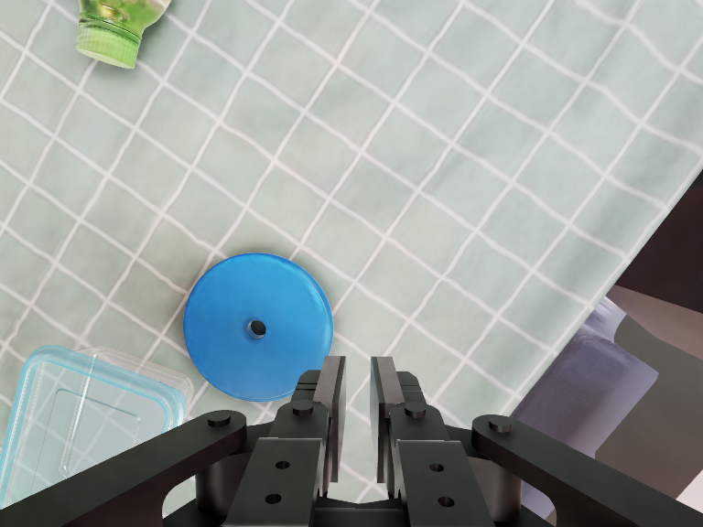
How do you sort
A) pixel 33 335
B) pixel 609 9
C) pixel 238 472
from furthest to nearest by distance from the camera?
pixel 33 335
pixel 609 9
pixel 238 472

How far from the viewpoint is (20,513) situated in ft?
0.25

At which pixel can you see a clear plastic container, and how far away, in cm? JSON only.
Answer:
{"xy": [124, 360], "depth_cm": 34.2}

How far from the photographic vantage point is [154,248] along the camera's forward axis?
0.35 meters

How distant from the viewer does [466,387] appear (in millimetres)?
342

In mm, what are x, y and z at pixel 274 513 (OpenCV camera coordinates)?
(-11, 37, 70)

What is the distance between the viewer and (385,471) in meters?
0.12

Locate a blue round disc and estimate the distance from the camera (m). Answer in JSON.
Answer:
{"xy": [242, 374], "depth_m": 0.342}

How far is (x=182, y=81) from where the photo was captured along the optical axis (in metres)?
0.33

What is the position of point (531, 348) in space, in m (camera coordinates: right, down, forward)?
(0.124, 0.058, 0.328)

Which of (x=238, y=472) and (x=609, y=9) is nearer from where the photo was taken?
(x=238, y=472)

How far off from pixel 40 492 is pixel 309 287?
25.3 centimetres

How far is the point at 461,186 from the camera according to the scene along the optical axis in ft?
1.06

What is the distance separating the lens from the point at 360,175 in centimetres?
33.2

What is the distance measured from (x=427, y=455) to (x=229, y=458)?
0.144 feet

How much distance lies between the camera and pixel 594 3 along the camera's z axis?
0.30 meters

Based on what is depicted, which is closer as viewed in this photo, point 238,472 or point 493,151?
point 238,472

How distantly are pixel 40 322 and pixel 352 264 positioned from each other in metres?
0.24

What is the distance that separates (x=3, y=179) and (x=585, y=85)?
416mm
